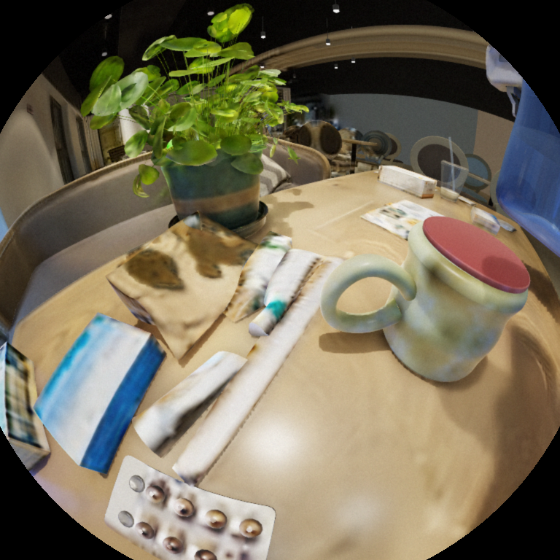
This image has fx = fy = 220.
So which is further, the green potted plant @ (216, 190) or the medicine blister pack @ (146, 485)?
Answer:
The green potted plant
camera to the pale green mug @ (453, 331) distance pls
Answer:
0.094m
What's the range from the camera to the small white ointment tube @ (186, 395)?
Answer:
0.109m
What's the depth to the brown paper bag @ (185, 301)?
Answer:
0.163m
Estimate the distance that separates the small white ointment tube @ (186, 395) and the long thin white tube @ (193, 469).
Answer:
0.046m
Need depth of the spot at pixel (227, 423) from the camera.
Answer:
0.104m
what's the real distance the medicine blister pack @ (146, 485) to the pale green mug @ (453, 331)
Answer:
0.197m
